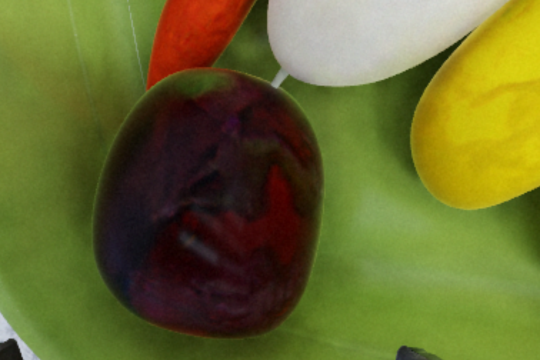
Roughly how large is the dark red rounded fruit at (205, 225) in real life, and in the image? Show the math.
Physical span ≈ 8.0 cm
Endpoints: (184, 334), (236, 71)
Span in the image = √((236 − 184)² + (334 − 71)²) = 268 px
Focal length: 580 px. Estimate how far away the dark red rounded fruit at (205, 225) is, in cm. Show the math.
Distance from the camera = focal length × physical span ÷ span in the image = 580 × 8.0 ÷ 268 = 17.3 cm
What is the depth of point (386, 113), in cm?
19.7
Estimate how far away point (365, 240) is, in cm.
21.7
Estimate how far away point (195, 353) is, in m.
0.197
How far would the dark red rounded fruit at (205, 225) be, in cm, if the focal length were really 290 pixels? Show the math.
Distance from the camera = focal length × physical span ÷ span in the image = 290 × 8.0 ÷ 268 = 8.7 cm
